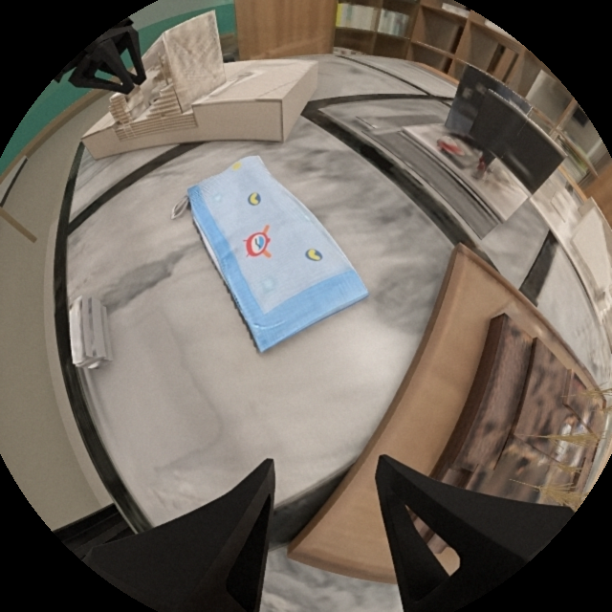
In this picture, how far from the camera is the white block @ (x=104, y=317)? (in metres) Digits only.
0.228
In this picture, how far from the camera is the dark grey panels @ (x=484, y=127)? (in metres) Digits only.
0.222
In this picture, how far from the camera is the white architectural model @ (x=172, y=107)? (in metres) Digits only.
0.264
In this picture, how far from the camera is the surface at (x=202, y=98)? (in metres) Digits only.
0.272
